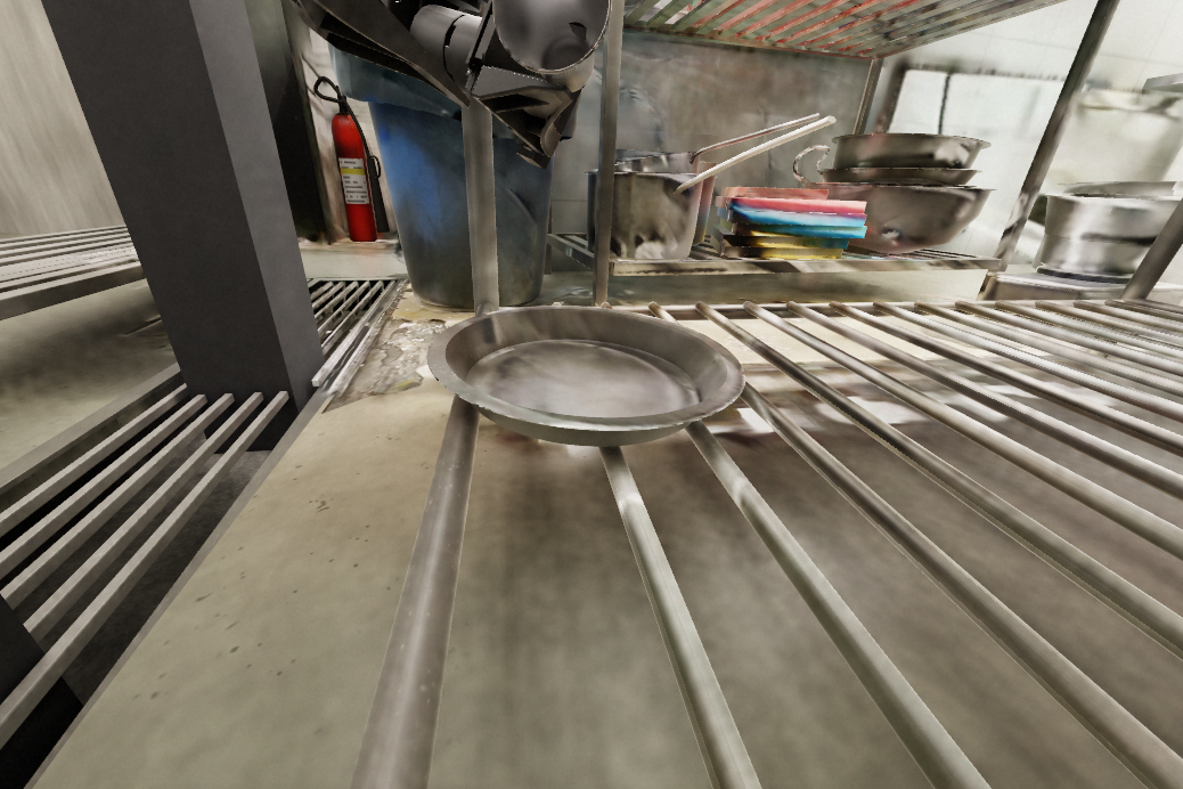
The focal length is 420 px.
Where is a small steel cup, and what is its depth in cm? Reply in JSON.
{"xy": [535, 8], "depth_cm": 25.1}
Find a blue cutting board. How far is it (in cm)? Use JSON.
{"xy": [834, 219], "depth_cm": 97.3}
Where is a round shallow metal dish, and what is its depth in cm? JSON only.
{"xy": [522, 383], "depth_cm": 37.8}
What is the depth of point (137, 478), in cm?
45.6
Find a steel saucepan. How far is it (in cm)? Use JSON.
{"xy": [666, 162], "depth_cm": 85.9}
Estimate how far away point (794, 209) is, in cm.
95.6
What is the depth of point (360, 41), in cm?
21.5
